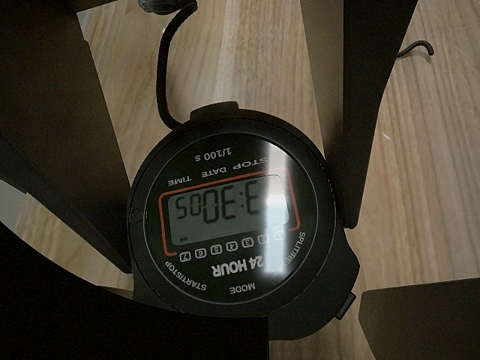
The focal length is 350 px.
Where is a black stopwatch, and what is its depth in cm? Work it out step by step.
Position in the image: (268, 193)
Endpoints: (132, 185), (353, 252)
Span in pixels = √((353 − 132)² + (252 − 185)²) = 231 px
True span ≈ 6.2 cm
Distance from the camera = focal length × true span ÷ span in pixels = 350 × 6.2 ÷ 231 = 9.4 cm
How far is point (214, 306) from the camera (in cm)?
8.3
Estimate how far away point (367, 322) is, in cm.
10.9
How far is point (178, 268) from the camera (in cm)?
8.7
